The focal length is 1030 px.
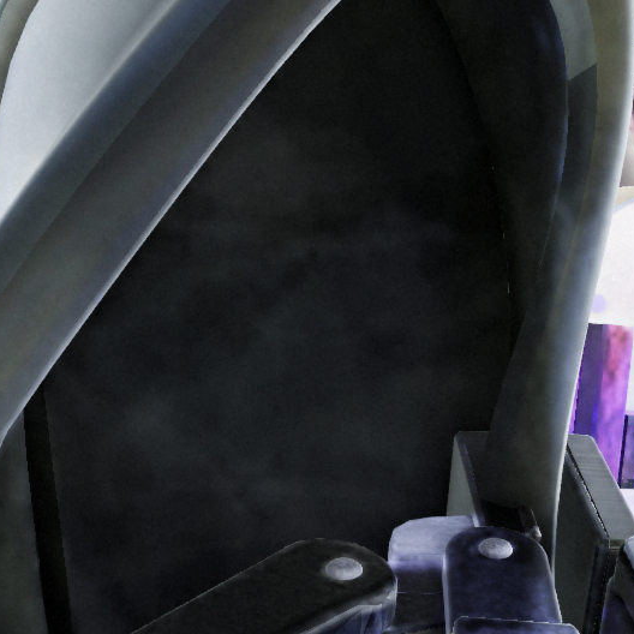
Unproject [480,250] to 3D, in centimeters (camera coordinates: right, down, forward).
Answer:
(2.6, -1.1, 16.6)

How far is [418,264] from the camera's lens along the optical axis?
0.162 metres

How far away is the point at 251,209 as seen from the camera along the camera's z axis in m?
0.151

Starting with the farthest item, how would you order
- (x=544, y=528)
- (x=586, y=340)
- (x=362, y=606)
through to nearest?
(x=586, y=340) > (x=544, y=528) > (x=362, y=606)

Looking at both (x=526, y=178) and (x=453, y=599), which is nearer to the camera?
(x=453, y=599)

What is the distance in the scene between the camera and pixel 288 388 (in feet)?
0.510

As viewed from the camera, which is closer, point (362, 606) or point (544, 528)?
point (362, 606)

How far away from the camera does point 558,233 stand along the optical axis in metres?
0.111

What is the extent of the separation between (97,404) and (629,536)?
73 millimetres

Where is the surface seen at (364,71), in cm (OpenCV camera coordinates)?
(0.7, -3.7, 15.6)

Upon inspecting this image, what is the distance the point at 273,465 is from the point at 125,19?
8.0cm

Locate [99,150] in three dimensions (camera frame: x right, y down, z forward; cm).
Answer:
(-1.8, -1.4, 8.7)

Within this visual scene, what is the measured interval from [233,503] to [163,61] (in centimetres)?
8.4

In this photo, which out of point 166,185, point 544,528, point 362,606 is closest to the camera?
point 166,185

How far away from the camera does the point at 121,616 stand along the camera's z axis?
0.483 feet

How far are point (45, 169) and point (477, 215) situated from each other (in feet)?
0.295

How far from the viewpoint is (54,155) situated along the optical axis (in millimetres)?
90

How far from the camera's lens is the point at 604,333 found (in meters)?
0.255

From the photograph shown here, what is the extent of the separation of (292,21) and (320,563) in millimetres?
60

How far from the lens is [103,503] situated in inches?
5.69

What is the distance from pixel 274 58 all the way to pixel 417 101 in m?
0.080

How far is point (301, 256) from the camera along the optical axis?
15.5 cm

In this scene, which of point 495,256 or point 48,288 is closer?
point 48,288
